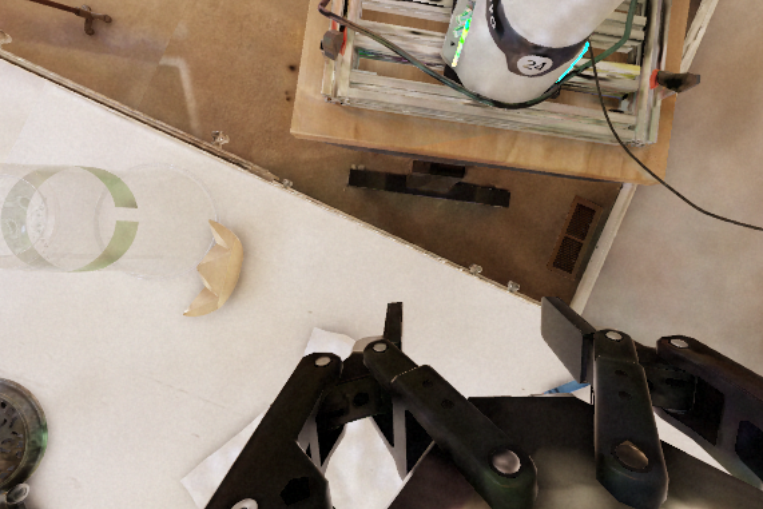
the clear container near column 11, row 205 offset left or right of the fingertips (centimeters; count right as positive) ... -23
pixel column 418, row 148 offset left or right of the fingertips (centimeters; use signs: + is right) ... -1
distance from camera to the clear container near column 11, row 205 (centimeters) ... 17
